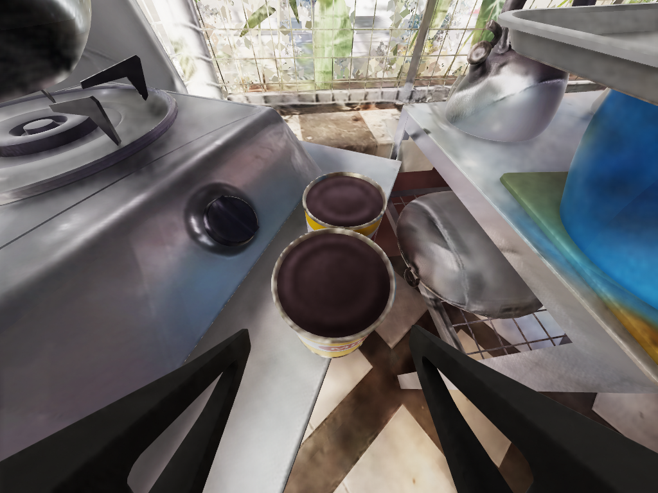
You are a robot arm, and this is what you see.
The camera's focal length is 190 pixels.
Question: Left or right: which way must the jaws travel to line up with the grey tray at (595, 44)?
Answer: Right.

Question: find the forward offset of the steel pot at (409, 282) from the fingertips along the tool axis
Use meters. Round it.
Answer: 0.26 meters.

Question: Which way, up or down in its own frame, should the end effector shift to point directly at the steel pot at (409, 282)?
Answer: Down.

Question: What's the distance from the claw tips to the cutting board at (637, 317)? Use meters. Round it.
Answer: 0.28 meters.

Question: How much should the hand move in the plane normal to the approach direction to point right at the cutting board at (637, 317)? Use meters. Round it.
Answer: Right by 0.27 meters; down by 0.03 meters.

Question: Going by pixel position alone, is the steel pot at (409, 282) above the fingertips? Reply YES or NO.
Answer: YES.

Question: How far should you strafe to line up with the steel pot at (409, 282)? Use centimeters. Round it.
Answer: Right by 16 centimeters.

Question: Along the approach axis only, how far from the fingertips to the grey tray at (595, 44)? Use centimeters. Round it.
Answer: 5 centimeters.

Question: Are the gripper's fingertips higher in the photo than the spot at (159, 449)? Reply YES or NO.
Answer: YES.

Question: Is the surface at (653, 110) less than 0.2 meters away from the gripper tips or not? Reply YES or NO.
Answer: NO.

